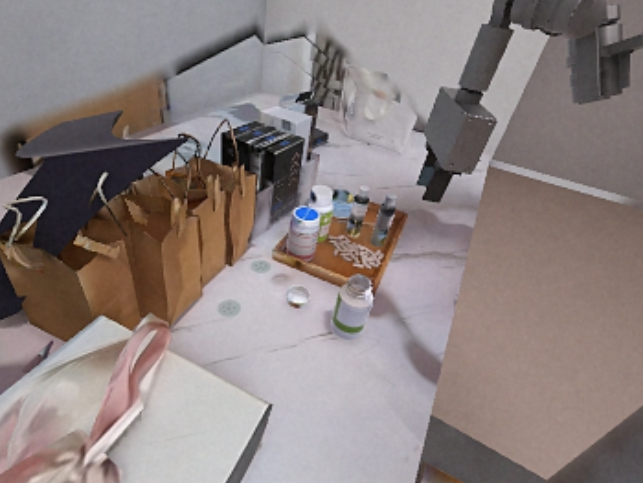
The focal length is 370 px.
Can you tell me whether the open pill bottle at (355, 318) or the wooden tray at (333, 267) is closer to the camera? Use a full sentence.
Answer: In this photo, of the open pill bottle at (355, 318) and the wooden tray at (333, 267), the one closer to the camera is the open pill bottle.
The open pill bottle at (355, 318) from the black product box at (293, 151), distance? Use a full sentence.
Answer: In the real scene, the open pill bottle at (355, 318) and the black product box at (293, 151) are separated by 13.6 inches, point to point.
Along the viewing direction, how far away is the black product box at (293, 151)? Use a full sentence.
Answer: By my estimate, the black product box at (293, 151) is 27.3 inches from the camera.
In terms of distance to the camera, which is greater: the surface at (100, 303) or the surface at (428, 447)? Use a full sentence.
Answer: Of the surface at (100, 303) and the surface at (428, 447), the more distant from the viewpoint is the surface at (428, 447).
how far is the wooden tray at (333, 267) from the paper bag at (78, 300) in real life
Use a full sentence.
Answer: From the paper bag at (78, 300) to the wooden tray at (333, 267) it is 15.8 inches.
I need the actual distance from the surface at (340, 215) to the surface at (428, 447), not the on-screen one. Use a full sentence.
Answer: A straight line from the surface at (340, 215) to the surface at (428, 447) would be 19.6 inches long.
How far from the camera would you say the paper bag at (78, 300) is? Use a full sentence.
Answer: Seen from the camera, the paper bag at (78, 300) lies at a depth of 15.9 inches.
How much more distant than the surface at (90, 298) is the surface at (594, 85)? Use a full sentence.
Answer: The surface at (594, 85) sits deeper in the scene than the surface at (90, 298), by 9.1 inches.
